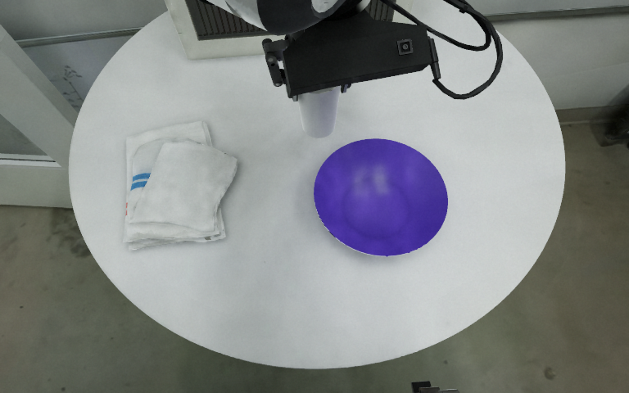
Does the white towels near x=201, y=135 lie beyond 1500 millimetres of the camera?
Nope.
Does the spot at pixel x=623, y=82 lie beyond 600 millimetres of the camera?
Yep.
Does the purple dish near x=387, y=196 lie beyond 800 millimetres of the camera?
Nope.
